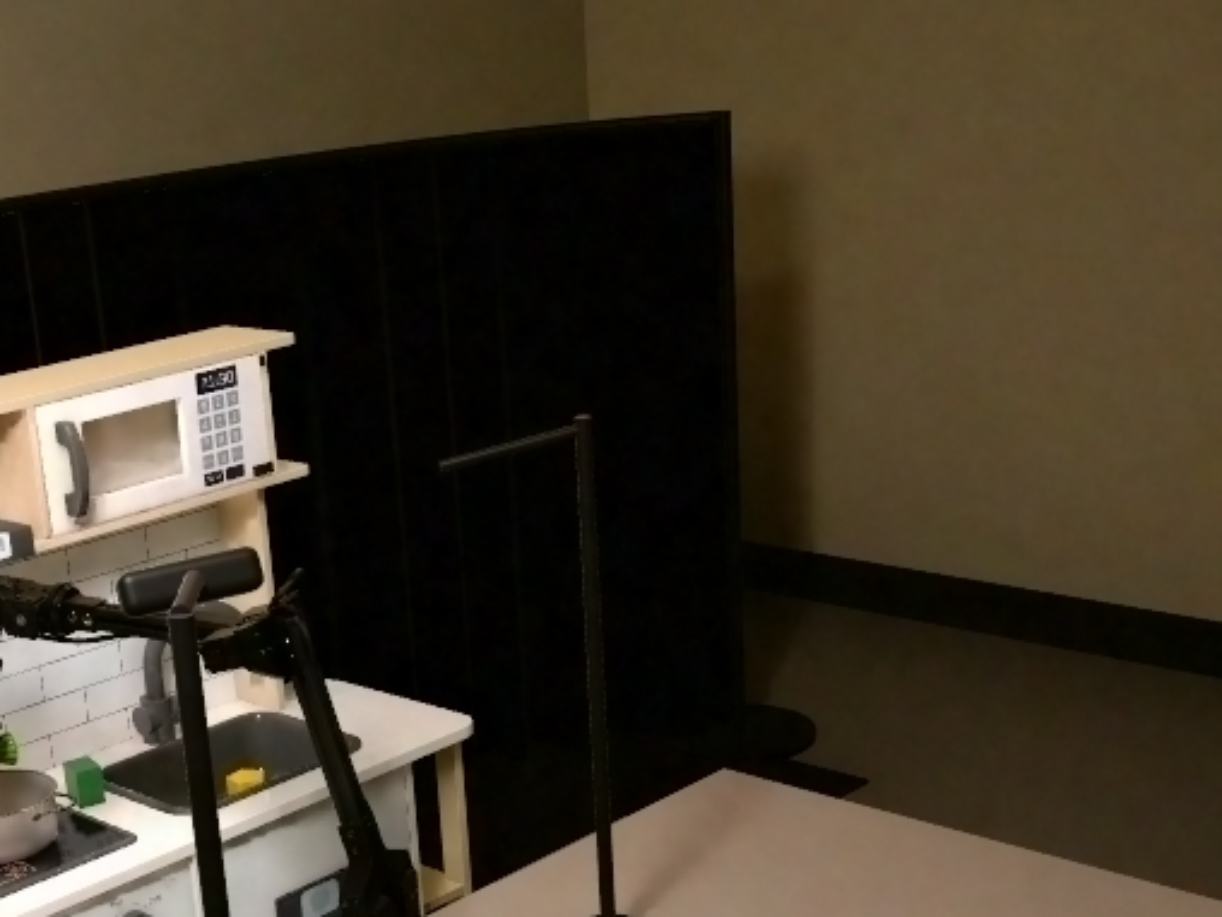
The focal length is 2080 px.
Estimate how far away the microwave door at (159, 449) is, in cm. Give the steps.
True span ≈ 12.2 cm
Edges: (143, 380), (171, 500)
Span in pixels = √((171 − 143)² + (500 − 380)²) = 123 px
Distance from the camera = focal length × true span ÷ span in pixels = 2080 × 12.2 ÷ 123 = 206.3 cm
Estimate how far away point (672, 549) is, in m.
3.442
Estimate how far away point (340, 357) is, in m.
3.242
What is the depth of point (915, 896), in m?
1.955
